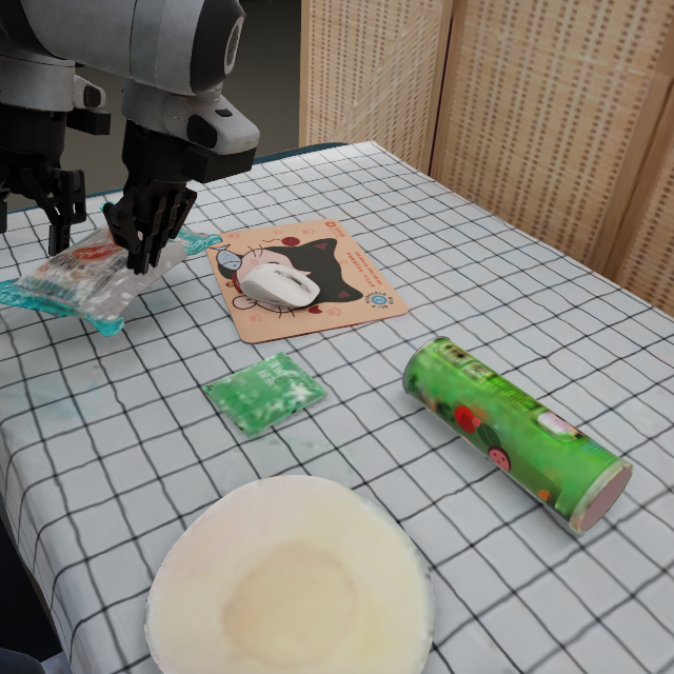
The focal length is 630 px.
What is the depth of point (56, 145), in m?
0.698
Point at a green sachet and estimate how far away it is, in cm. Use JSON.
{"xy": [257, 394], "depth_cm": 63.4}
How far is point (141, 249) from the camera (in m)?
0.665
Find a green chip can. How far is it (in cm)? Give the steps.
Location: (521, 418)
Endpoints: (418, 348), (589, 487)
Apparent size = sqrt((589 - 418)^2 + (487 - 348)^2) = 220 px
Actual size: about 19.5 cm
Depth = focal length * actual size / apparent size = 630 * 19.5 / 220 = 55.8 cm
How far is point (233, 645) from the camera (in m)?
0.437
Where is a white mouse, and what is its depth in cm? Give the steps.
Location: (295, 286)
Endpoints: (245, 276), (316, 296)
Apparent size = sqrt((316 - 245)^2 + (296 - 276)^2) = 74 px
Actual size: about 9.2 cm
Depth = focal length * actual size / apparent size = 630 * 9.2 / 74 = 78.3 cm
